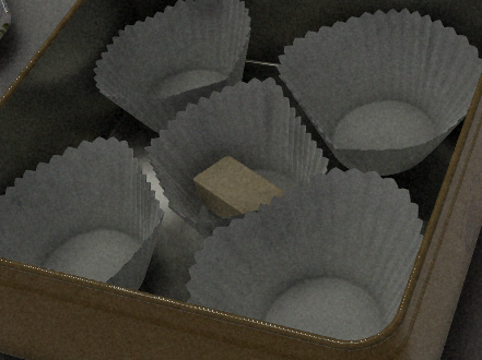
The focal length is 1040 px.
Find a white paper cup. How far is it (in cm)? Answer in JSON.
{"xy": [409, 92], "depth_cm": 43.7}
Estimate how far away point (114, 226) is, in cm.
41.4
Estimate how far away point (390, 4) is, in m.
0.428
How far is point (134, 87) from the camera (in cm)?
46.4
